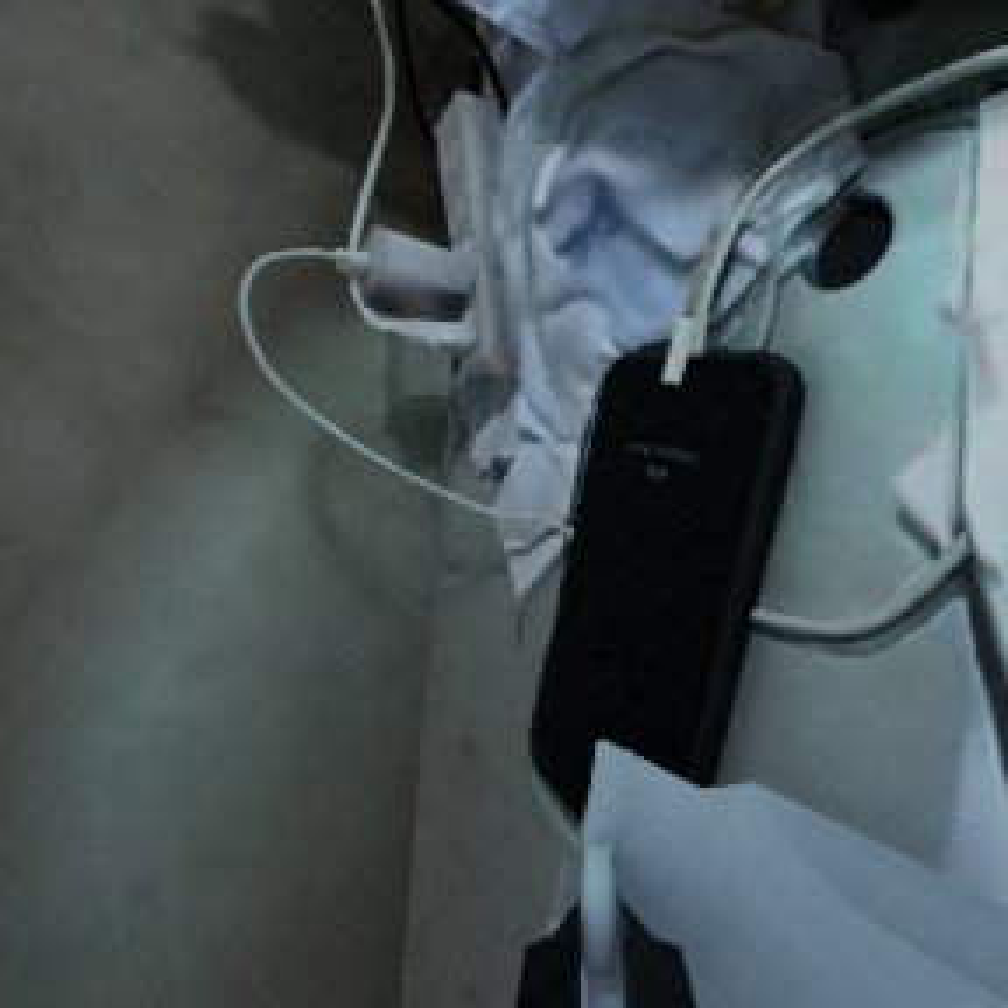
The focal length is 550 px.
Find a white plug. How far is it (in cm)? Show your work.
Position in the image: (414, 330)
Endpoints: (399, 334), (468, 340)
Size in pixels = √((468 - 399)² + (340 - 334)²) = 69 px
Actual size ≈ 3.0 cm
Distance from the camera = focal length · actual size / size in pixels = 550 · 3.0 / 69 = 23.9 cm
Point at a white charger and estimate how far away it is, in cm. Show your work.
Position in the image: (411, 274)
Endpoints: (368, 264), (464, 292)
Size in pixels = √((464 - 368)² + (292 - 264)²) = 100 px
Actual size ≈ 4.1 cm
Distance from the camera = focal length · actual size / size in pixels = 550 · 4.1 / 100 = 22.6 cm
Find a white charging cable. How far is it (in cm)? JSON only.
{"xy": [694, 334], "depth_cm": 16.9}
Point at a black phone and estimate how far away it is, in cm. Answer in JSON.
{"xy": [645, 558], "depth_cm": 17.7}
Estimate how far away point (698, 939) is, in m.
0.13
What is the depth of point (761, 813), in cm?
11.5
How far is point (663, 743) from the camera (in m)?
0.16
